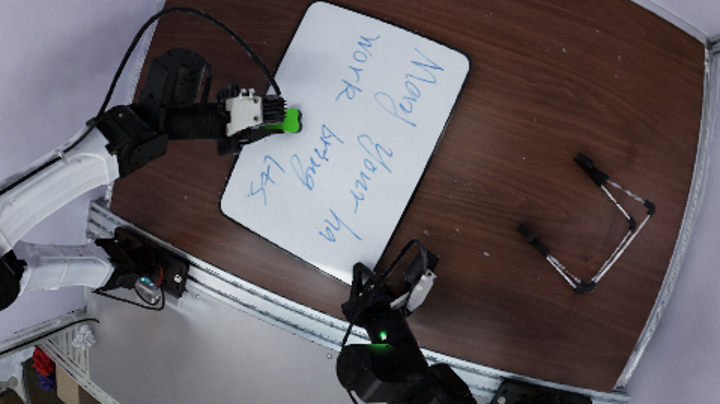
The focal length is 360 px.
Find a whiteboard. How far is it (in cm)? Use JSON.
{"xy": [335, 200], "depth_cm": 56.6}
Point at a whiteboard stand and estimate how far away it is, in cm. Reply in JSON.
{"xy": [523, 232], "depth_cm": 47.8}
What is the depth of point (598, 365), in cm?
46.4
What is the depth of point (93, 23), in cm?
56.5
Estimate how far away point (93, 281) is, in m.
0.469
